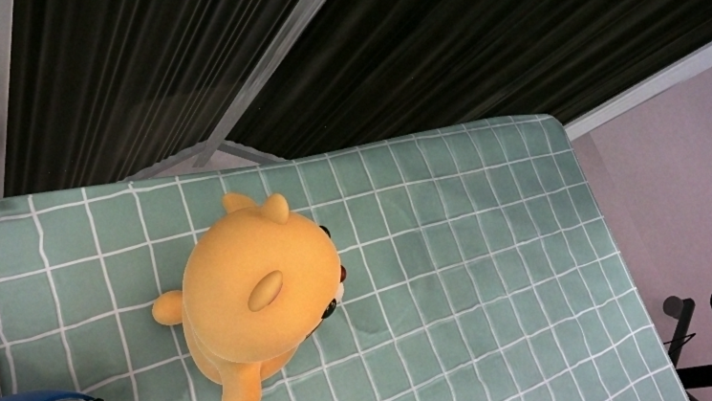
Input: What depth does the camera see point (601, 297) at? In millimeters, please.
Output: 731mm.
Input: how far away is point (528, 136) from the camera in this shot
In millimeters, please.
Output: The camera is 759mm from point (528, 136).
Input: Say which is more distant from the camera: point (123, 311) or point (345, 340).
Output: Point (345, 340) is more distant.
Input: Please verify whether the lens is less than 200mm from point (353, 283).
Output: No.
Input: What's the camera's distance to point (333, 296)? In millimeters, please.
Output: Roughly 365mm.
Input: What distance separates point (537, 226) from the camera? In millimeters, please.
Output: Looks like 718mm.
Input: Measure point (601, 297) to point (528, 136), straight line. In millimeters, please.
Output: Somewhere around 203mm.
